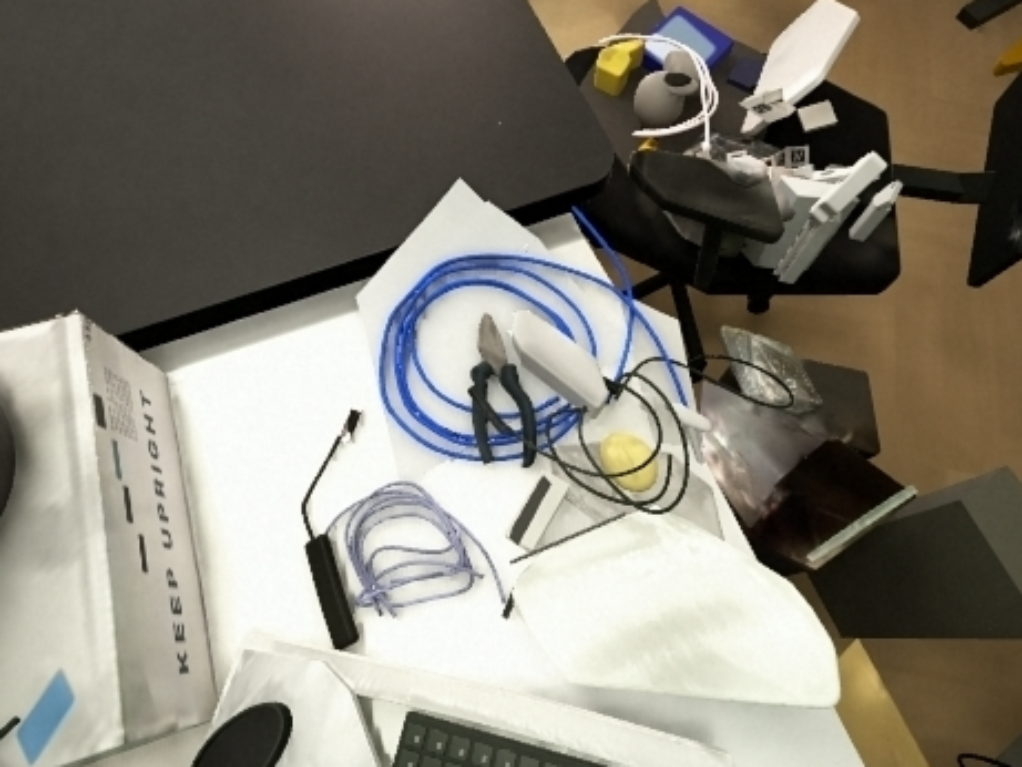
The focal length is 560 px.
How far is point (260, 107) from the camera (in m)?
0.631
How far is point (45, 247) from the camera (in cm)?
56.2
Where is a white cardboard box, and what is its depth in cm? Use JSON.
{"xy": [109, 584], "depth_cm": 38.5}
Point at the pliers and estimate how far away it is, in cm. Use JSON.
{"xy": [486, 338], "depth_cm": 57.3}
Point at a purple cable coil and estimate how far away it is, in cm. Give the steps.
Location: (358, 566)
Endpoints: (359, 582), (471, 532)
Span in the image = √((471 - 359)² + (582 - 532)²) = 123 px
Actual span ≈ 10.6 cm
Depth = focal length · actual span / span in the image = 560 · 10.6 / 123 = 48.3 cm
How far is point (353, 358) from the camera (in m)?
0.571
